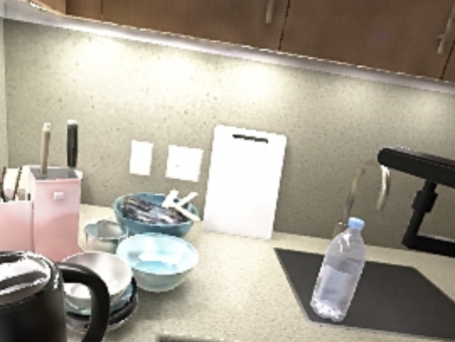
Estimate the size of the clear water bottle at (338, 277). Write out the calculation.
Real span ≈ 22.5 cm
Edge pixels: (326, 318), (354, 229)
Apparent span = sqrt((354 - 326)^2 + (318 - 229)^2) = 93 px
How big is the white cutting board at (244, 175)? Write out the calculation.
Real span ≈ 36.8 cm
Edge pixels: (235, 235), (251, 131)
Apparent span = sqrt((251 - 235)^2 + (235 - 131)^2) = 105 px
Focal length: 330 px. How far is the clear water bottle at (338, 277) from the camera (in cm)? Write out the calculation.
Depth = focal length * real span / apparent span = 330 * 22.5 / 93 = 79.8 cm
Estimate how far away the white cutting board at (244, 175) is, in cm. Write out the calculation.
Depth = focal length * real span / apparent span = 330 * 36.8 / 105 = 115.7 cm
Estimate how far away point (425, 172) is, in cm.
47.7
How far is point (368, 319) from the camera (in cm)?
82.9
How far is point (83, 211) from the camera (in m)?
1.162
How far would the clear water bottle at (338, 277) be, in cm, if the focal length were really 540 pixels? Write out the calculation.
Depth = focal length * real span / apparent span = 540 * 22.5 / 93 = 130.6 cm
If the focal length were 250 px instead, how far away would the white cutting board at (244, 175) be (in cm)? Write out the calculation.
Depth = focal length * real span / apparent span = 250 * 36.8 / 105 = 87.6 cm
